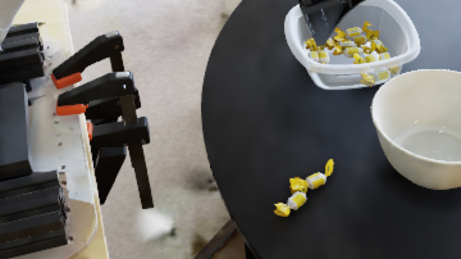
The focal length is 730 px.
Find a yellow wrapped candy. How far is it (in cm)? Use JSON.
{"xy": [292, 201], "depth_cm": 84.5}
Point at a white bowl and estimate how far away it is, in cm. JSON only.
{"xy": [434, 142], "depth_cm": 90.7}
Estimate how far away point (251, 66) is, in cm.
106.2
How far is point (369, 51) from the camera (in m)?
1.050
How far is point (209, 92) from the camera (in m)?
1.022
